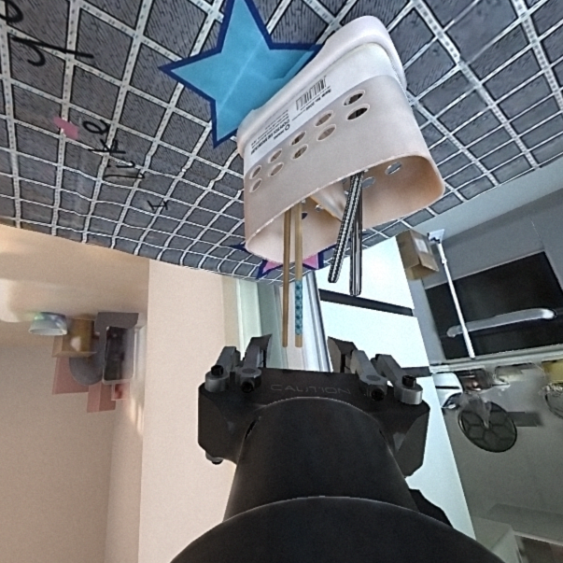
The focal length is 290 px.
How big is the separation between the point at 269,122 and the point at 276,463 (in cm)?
28.8

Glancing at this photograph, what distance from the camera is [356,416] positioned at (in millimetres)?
84

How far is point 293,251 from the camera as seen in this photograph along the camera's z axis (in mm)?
318

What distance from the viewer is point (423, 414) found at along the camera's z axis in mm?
108

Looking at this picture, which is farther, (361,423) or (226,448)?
(226,448)

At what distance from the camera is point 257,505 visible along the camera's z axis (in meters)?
0.055

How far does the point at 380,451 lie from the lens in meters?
0.073

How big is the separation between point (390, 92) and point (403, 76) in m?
0.075

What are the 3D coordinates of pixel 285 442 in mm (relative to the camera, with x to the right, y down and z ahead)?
(1, 40, 70)

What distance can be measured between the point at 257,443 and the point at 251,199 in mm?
227

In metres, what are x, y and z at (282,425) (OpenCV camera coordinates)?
(0.000, 0.040, 0.078)

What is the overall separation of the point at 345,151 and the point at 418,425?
0.175m

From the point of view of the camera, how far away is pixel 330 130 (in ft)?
0.985

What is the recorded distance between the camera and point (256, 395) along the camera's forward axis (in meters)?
0.112

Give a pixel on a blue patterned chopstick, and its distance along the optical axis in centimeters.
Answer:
(298,317), 32.5 centimeters

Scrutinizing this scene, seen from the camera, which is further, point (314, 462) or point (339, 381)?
point (339, 381)

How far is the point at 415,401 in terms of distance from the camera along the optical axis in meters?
0.111

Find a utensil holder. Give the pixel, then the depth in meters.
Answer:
(359,51), 0.232 meters

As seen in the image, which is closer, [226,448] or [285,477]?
[285,477]
